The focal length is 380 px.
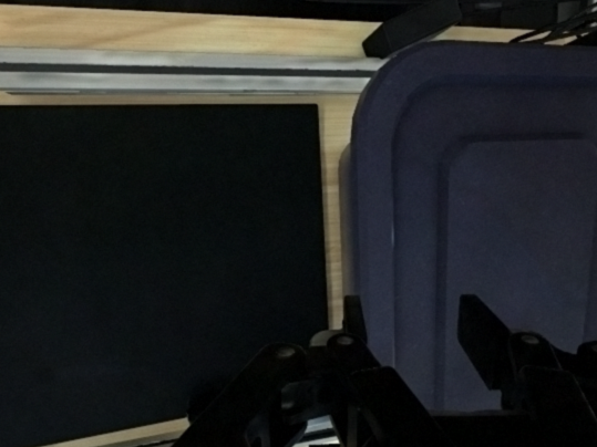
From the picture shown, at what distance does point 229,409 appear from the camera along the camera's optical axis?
87 mm

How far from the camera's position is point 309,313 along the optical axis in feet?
1.65

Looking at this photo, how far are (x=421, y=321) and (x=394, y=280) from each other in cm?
4.5

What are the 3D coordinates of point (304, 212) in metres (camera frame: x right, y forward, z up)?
(0.012, 0.485, 0.011)

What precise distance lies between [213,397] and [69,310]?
19.2 centimetres

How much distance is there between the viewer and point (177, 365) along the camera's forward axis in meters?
0.48

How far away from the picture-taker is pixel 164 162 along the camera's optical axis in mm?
450

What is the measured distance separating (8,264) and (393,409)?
0.49 m

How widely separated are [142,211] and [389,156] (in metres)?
0.30

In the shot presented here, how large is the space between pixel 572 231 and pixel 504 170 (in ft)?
0.30

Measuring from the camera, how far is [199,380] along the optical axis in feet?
1.61

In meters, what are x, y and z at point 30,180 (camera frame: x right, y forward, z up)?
(-0.275, 0.432, 0.042)

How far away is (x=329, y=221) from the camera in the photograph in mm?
510

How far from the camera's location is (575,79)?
28.8 centimetres

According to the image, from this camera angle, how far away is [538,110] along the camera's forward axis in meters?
0.29

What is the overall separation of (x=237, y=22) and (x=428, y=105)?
0.930 ft

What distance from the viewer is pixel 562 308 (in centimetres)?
31.6

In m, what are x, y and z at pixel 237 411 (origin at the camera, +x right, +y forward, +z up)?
(-0.013, 0.086, -0.043)
